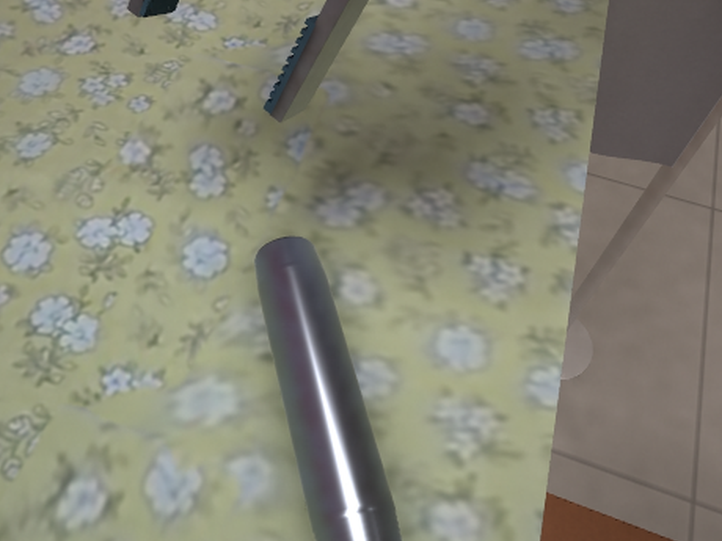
What is the distance between the camera and the silver steel pipe located at 300,325, in inches?
=> About 10.8 inches.
Figure out the depth difference between the surface at 719,384 and the closer surface at 200,334
[inches]
=> About 33.4 inches.
Work out how far the surface at 587,123 is from the camera's viewpoint. [inches]
=> About 15.8 inches.
What depth would a depth sensor at the camera report for the surface at 286,378, in inches?
=> About 10.6 inches.
